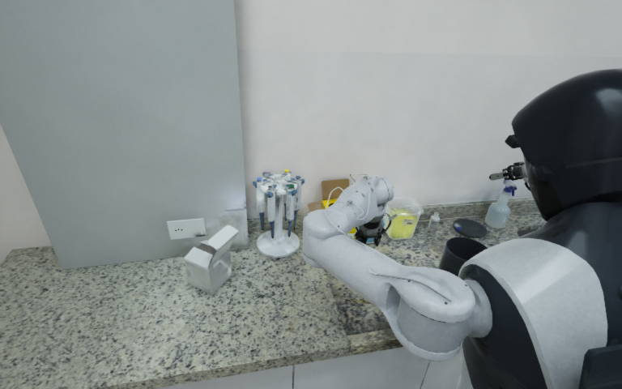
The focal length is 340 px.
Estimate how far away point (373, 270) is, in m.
0.62
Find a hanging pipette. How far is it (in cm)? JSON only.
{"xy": [261, 211], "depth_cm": 119.7}
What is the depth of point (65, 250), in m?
1.11
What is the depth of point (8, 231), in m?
1.18
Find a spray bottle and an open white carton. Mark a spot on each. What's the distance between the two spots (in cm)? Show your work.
Spray bottle: pixel (495, 215), depth ≈ 147.8 cm
Open white carton: pixel (222, 270), depth ≈ 108.4 cm
Difference across the image ≈ 109.8 cm
Depth difference = 147.8 - 108.4 = 39.4 cm
Straight-line distance = sqrt(difference across the image^2 + depth difference^2) = sqrt(109.8^2 + 39.4^2) = 116.7 cm
